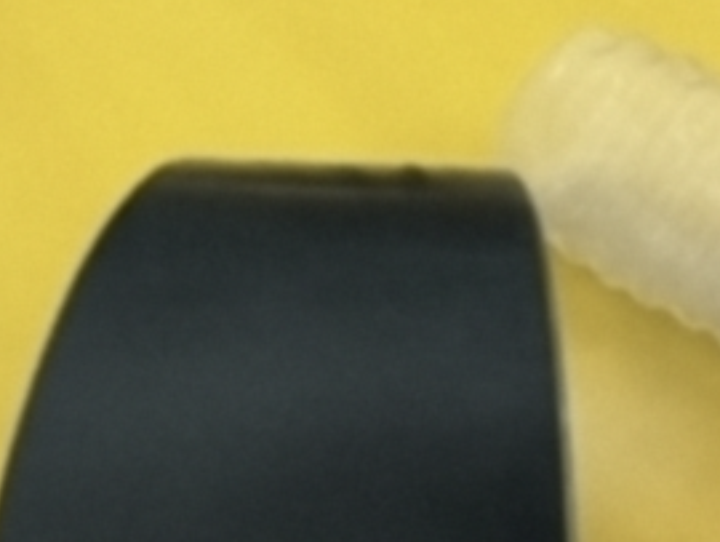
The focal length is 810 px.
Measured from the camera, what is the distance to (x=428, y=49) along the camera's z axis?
305 mm

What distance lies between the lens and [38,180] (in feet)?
0.875

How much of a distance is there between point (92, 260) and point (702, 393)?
17.8cm

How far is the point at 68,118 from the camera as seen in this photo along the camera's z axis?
0.935ft

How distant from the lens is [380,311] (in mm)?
78

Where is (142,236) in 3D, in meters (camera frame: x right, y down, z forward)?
(-0.024, -0.004, 0.087)

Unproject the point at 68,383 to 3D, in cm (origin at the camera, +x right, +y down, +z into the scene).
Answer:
(-2.7, 1.0, 7.4)

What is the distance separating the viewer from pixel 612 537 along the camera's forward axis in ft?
0.624

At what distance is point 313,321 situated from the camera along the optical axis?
0.077 meters

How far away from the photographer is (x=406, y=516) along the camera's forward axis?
0.219 ft

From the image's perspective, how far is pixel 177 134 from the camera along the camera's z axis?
27.9 centimetres

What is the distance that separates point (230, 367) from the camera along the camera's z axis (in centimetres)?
7.4

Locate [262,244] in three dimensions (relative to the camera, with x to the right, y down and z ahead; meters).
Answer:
(-0.010, -0.003, 0.086)
